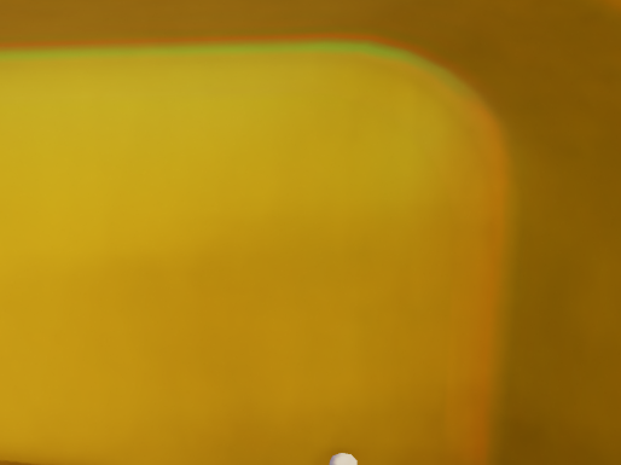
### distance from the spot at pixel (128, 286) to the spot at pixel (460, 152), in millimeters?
Approx. 36 mm.

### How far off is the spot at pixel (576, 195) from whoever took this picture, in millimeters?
Approx. 73 mm.

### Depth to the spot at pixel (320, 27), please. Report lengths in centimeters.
Approx. 7.0 cm.

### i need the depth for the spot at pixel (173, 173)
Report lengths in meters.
Approx. 0.084 m.

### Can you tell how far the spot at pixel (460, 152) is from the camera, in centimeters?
Approx. 8.2 cm.

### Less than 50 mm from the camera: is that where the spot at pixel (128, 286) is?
No.

